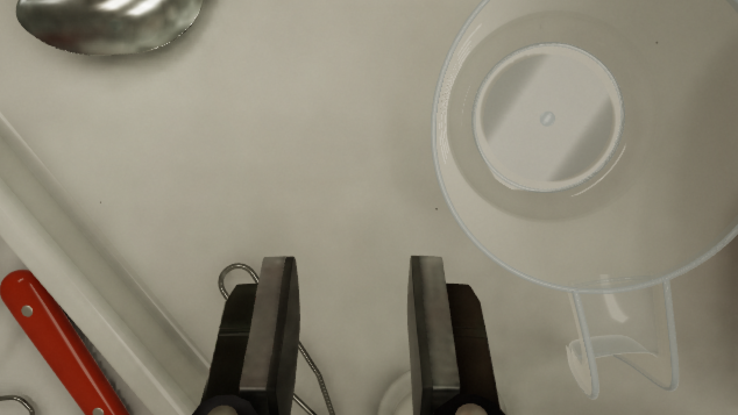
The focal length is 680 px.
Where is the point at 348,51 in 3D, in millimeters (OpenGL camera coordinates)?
(-7, 57, -250)

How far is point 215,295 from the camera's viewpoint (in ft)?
0.883

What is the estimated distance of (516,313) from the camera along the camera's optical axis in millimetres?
258

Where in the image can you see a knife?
(38, 314)

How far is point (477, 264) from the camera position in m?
0.257

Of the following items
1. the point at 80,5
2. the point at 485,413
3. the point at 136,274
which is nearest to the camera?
the point at 485,413

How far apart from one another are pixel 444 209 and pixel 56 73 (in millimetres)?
157

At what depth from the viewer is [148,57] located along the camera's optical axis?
0.258 m

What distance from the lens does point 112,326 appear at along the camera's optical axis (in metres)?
0.249

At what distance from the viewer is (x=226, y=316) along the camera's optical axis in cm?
13.6

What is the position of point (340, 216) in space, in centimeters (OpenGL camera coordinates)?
(-1.1, -0.4, -25.9)

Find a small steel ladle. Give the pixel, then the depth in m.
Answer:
(327, 401), 0.268 m

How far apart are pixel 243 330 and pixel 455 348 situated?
0.134ft

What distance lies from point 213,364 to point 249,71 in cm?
15.2

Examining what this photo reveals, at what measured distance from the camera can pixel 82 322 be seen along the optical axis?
249mm

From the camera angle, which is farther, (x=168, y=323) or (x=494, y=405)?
(x=168, y=323)

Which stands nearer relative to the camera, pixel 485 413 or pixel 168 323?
pixel 485 413

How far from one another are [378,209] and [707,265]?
12.1 cm

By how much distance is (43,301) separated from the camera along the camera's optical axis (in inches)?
10.77
